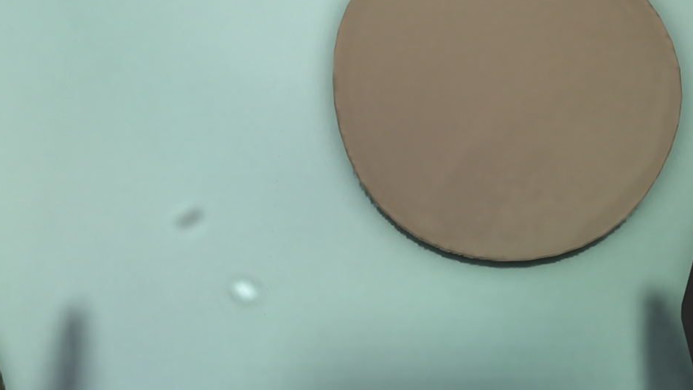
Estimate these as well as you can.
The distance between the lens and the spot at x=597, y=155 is 119 mm.
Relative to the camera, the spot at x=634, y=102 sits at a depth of 119 mm.
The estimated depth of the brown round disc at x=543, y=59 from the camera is 121 mm.
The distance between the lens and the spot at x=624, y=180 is 118 mm.
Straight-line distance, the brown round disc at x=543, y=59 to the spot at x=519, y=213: 25 mm.
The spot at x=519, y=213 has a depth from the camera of 119 mm.
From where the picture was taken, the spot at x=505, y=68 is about 122 mm away.
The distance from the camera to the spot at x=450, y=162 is 121 mm.
